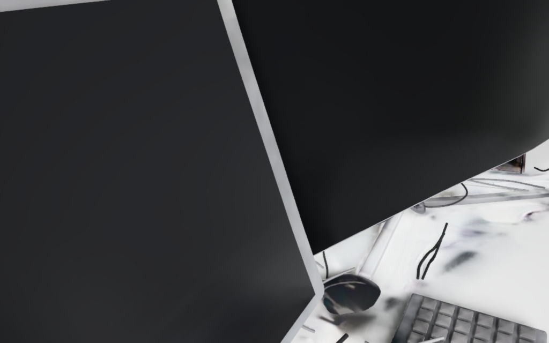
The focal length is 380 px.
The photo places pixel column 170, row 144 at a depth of 23 cm.
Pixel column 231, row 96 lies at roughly 27 cm from the camera.
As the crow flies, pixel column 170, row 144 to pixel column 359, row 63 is 26 cm.
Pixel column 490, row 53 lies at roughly 51 cm from the camera.
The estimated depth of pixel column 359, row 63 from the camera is 41 cm.
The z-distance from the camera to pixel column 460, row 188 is 70 cm.
